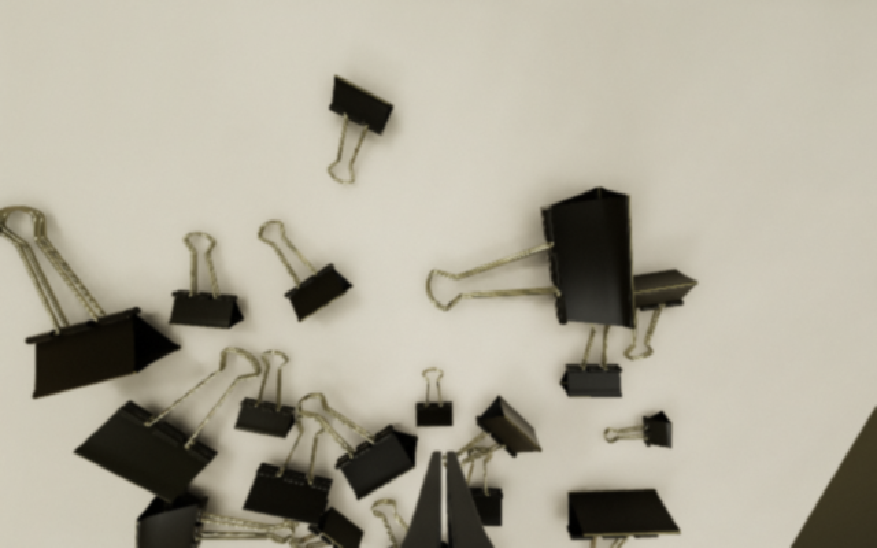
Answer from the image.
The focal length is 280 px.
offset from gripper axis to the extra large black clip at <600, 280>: Right 6 cm / up 7 cm.
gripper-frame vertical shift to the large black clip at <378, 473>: Down 4 cm.
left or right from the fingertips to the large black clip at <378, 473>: Left.
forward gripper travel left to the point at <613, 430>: 4 cm.
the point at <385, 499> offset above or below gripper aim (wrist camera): Down 9 cm.
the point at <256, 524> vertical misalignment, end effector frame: Down 11 cm.
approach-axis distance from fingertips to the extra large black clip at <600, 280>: 2 cm.
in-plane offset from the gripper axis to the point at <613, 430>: Right 9 cm / down 3 cm.
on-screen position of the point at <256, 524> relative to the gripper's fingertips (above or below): Below.
